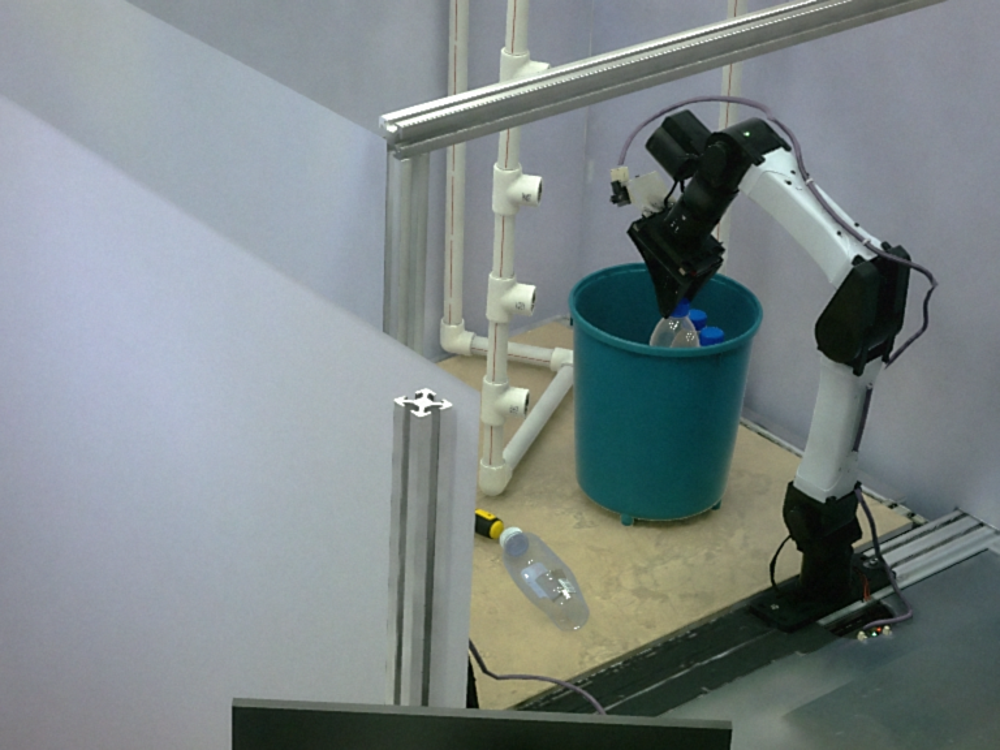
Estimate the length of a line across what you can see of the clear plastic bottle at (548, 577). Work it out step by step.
Actual span ≈ 6.3 cm
Opposite edges: (528, 598), (565, 562)
Apparent span = √((565 − 528)² + (598 − 562)²) = 52 px
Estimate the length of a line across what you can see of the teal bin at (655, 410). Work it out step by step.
Actual span ≈ 21.9 cm
Opposite edges: (572, 396), (745, 389)
Apparent span = √((745 − 572)² + (396 − 389)²) = 173 px
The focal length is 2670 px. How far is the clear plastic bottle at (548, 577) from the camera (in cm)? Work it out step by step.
Distance from the camera = focal length × actual span ÷ apparent span = 2670 × 6.3 ÷ 52 = 323.5 cm
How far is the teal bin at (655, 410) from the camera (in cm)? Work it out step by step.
Distance from the camera = focal length × actual span ÷ apparent span = 2670 × 21.9 ÷ 173 = 338.0 cm
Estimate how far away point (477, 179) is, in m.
3.764
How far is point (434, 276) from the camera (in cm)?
378.4
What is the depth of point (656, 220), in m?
3.253
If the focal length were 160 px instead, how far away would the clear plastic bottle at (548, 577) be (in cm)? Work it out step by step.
Distance from the camera = focal length × actual span ÷ apparent span = 160 × 6.3 ÷ 52 = 19.4 cm
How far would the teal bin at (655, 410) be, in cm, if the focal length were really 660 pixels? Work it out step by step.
Distance from the camera = focal length × actual span ÷ apparent span = 660 × 21.9 ÷ 173 = 83.5 cm
